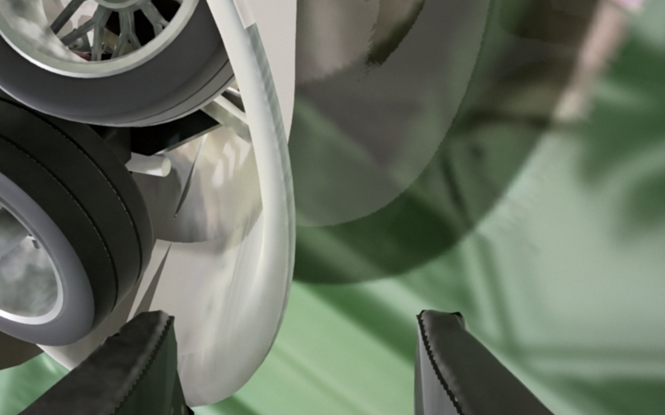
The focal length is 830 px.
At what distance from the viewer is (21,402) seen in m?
0.269

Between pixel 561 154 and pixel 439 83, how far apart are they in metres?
0.024

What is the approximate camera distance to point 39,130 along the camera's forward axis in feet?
0.451

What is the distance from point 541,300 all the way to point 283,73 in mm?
69

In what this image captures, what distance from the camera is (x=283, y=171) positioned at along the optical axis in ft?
0.357

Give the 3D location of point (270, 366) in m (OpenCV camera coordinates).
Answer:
(-0.015, 0.039, 0.204)

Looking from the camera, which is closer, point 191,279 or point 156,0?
point 156,0

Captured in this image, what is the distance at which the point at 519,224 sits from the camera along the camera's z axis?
15.3cm

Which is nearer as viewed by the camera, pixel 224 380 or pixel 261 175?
pixel 261 175

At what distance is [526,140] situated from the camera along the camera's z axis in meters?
0.144

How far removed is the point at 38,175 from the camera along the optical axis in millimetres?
133

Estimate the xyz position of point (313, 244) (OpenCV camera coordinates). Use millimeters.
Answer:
(-4, 8, 178)

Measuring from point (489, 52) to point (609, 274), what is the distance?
0.046m

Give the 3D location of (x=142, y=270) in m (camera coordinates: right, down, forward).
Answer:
(-0.036, 0.012, 0.156)

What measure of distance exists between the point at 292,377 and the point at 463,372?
129 millimetres

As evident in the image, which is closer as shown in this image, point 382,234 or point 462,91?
point 462,91

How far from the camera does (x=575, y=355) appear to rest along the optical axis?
161mm

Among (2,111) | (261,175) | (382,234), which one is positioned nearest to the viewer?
(261,175)

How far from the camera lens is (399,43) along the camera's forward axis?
5.74 inches

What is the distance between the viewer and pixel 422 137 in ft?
0.502

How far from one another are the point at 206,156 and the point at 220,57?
0.180 ft

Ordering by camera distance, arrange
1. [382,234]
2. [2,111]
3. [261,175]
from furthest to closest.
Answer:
[382,234], [2,111], [261,175]
